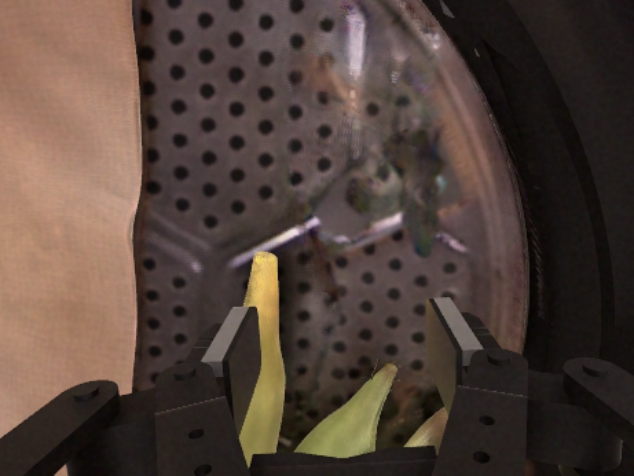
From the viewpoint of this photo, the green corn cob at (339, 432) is 25 centimetres away.
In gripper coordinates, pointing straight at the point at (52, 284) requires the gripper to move down.
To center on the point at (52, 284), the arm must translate left.
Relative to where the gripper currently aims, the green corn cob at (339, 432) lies 0 centimetres left and 9 centimetres down.
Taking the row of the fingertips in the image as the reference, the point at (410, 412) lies below it.
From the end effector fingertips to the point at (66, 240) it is 18 centimetres.
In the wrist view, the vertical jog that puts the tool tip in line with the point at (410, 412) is 10 centimetres down.
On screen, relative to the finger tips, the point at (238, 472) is lower.
